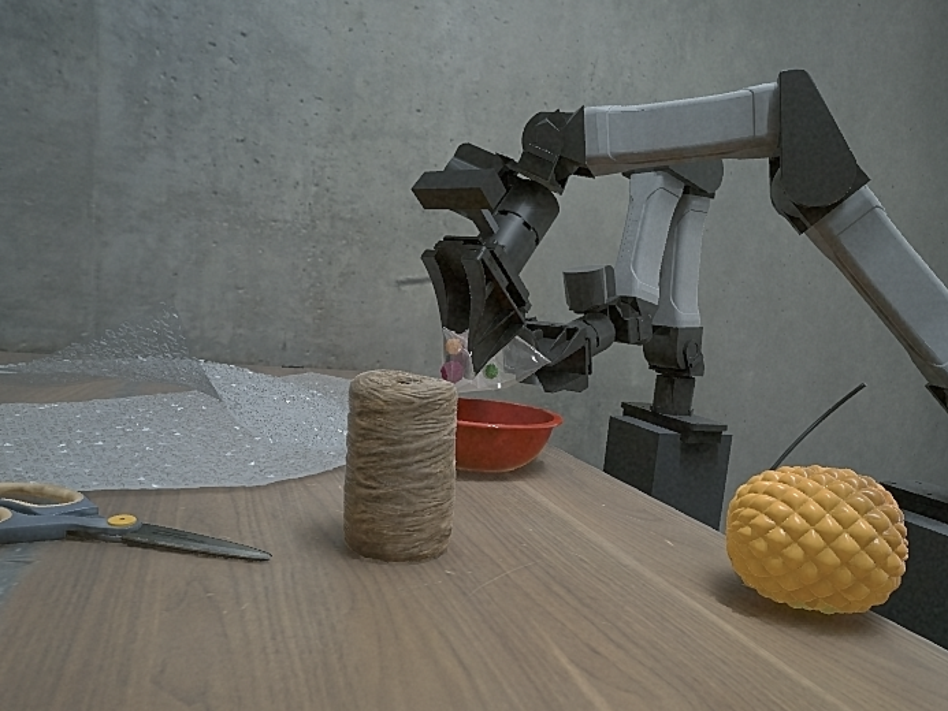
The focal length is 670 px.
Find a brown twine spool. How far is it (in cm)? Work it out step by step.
Location: (393, 454)
Edge pixels: (397, 561), (402, 372)
Size in the image = √((402 − 397)² + (561 − 372)²) = 189 px
Actual size ≈ 11.7 cm
Depth = focal length × actual size ÷ size in the image = 670 × 11.7 ÷ 189 = 41.5 cm
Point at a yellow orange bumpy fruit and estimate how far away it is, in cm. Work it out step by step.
Location: (780, 547)
Edge pixels: (817, 464), (817, 609)
Size in the image = 609 − 464 = 145 px
Actual size ≈ 8.3 cm
Depth = focal length × actual size ÷ size in the image = 670 × 8.3 ÷ 145 = 38.4 cm
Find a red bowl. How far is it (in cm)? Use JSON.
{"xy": [515, 427], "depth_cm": 60.5}
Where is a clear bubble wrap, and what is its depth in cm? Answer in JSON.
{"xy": [126, 435], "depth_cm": 62.5}
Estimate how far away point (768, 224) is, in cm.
176.0
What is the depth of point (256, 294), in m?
1.268
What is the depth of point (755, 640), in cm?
35.4
